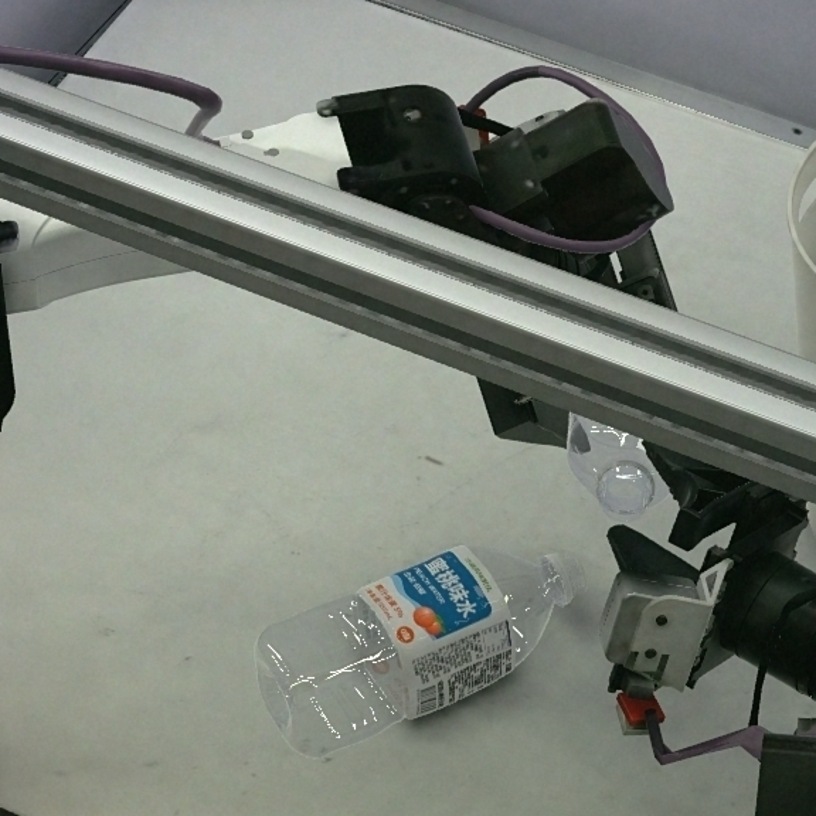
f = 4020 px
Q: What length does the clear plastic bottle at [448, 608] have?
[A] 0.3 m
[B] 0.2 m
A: [B]
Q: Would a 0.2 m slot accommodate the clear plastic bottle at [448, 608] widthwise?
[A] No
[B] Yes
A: [B]
